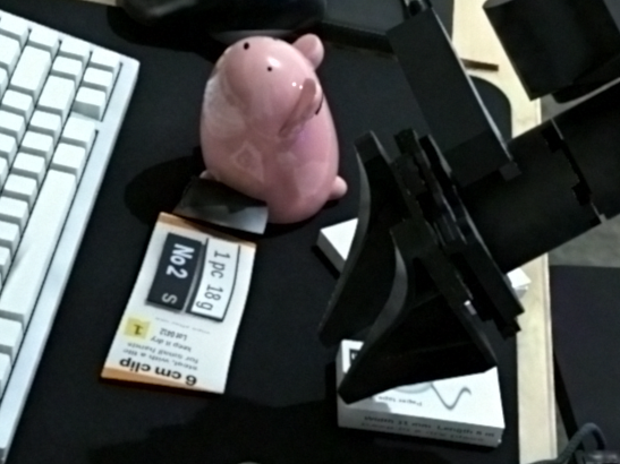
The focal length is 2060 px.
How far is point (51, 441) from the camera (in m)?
1.030
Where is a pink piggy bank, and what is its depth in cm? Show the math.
Pixel: (272, 126)
Opposite edges: (200, 142), (331, 119)
Apparent size = sqrt((331 - 200)^2 + (142 - 119)^2) = 133 px
Real size: about 7.5 cm
Depth = focal length * real size / apparent size = 2060 * 7.5 / 133 = 116.2 cm
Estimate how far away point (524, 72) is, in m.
0.971
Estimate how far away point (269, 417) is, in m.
1.075
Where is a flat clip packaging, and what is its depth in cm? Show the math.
Pixel: (178, 312)
Opposite edges: (131, 294), (236, 329)
Apparent size = sqrt((236 - 131)^2 + (329 - 294)^2) = 111 px
Real size: about 6.0 cm
Depth = focal length * real size / apparent size = 2060 * 6.0 / 111 = 111.4 cm
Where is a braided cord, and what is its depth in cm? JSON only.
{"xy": [559, 461], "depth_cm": 109.9}
